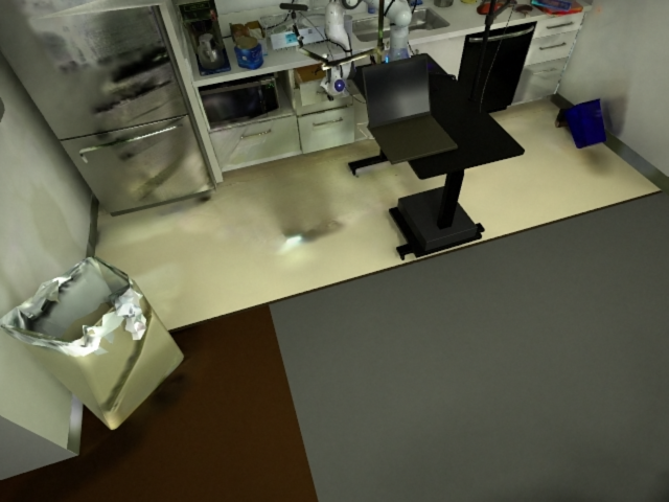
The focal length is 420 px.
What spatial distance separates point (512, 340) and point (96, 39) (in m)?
2.824

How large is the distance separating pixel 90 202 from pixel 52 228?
0.742 metres

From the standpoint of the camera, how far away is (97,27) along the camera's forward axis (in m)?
2.183

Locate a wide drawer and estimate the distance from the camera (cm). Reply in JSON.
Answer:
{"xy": [283, 137], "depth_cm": 330.7}

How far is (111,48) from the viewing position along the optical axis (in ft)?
7.454

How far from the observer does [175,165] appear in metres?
2.916

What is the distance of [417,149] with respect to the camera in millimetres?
2178

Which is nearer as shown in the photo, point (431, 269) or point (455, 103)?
point (455, 103)

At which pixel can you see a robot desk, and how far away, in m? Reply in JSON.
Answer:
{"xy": [434, 224], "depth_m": 2.682}

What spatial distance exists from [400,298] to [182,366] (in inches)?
53.16

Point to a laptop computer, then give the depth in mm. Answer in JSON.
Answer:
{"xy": [386, 107], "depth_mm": 2286}

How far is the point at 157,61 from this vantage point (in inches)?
94.28

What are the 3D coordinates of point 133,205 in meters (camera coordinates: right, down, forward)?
(-1.477, -0.334, 3.049)

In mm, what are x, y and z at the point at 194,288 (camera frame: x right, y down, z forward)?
(-912, 243, 2716)

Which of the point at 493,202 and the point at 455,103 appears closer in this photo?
the point at 455,103

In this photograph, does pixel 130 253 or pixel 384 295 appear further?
pixel 130 253

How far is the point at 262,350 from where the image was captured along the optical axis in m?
2.407

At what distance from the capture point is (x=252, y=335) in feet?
8.120

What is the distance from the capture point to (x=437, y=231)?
103.93 inches

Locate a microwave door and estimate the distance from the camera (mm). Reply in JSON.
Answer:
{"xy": [215, 110], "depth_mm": 3026}

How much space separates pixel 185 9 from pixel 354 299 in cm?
203.7
